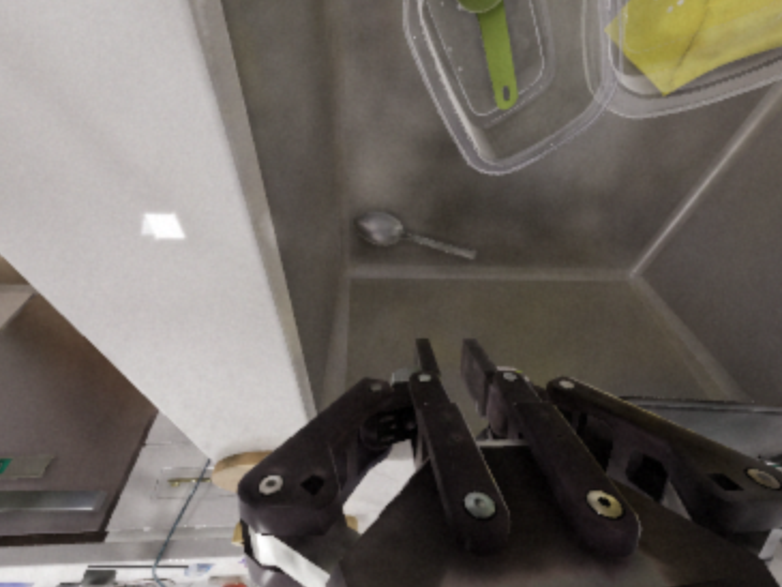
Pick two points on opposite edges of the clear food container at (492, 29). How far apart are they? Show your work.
Actual size ≈ 13.6 cm
Edge pixels: (404, 29), (622, 29)
Size in the image = 622 - 404 = 218 px
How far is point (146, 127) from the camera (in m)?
0.080
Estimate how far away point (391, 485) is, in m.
0.331
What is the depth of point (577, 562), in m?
0.062
